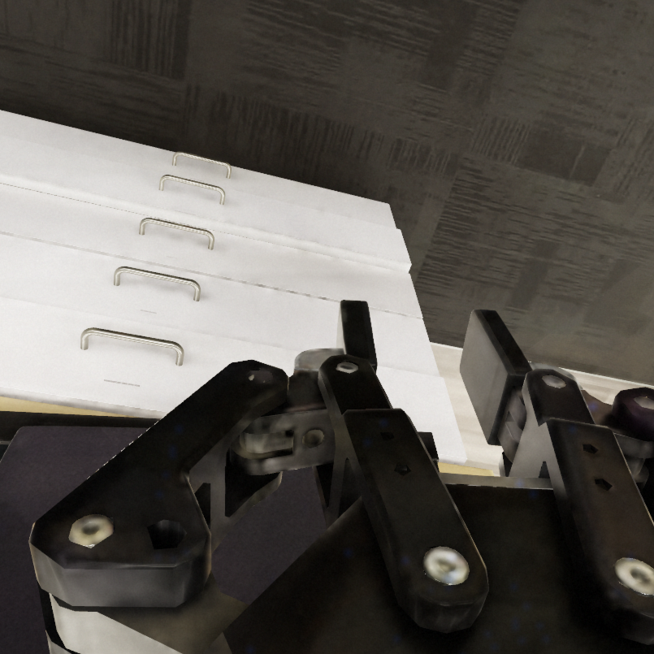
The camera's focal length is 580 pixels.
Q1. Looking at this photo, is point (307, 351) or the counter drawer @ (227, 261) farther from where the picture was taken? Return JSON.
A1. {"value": "counter drawer @ (227, 261)"}

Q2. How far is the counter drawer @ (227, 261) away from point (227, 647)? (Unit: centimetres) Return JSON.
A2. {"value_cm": 82.2}

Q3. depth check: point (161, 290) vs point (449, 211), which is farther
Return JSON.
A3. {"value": "point (449, 211)"}

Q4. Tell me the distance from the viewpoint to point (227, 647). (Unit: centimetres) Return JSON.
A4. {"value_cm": 6.8}

